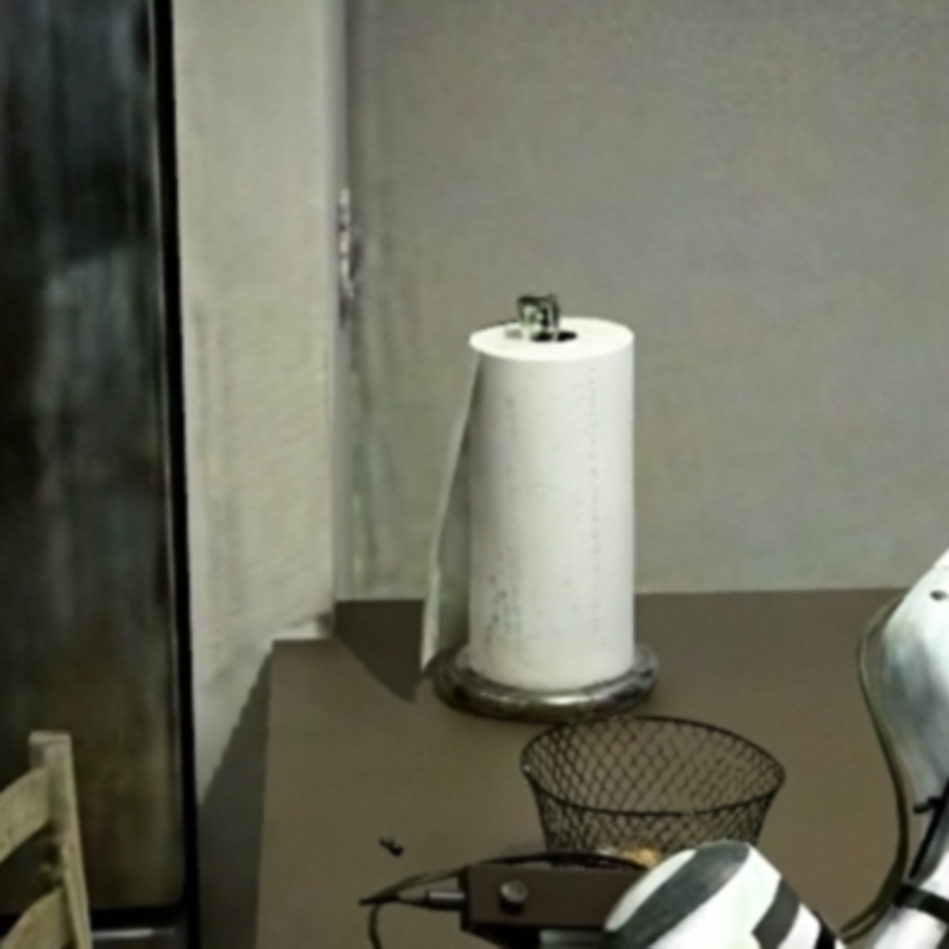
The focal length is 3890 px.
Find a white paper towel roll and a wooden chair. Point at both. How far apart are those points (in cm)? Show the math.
White paper towel roll: at (570, 580), depth ≈ 315.3 cm
Wooden chair: at (53, 776), depth ≈ 303.8 cm
Difference in the image plane ≈ 42.8 cm
Depth difference = 315.3 − 303.8 = 11.5 cm
Total distance = √(difference in the image plane² + depth difference²) = √(42.8² + 11.5²) = 44.3 cm
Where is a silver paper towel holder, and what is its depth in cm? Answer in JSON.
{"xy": [461, 691], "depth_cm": 319.3}
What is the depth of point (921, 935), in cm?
233.5
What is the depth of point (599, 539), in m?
3.154
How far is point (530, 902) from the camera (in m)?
2.386
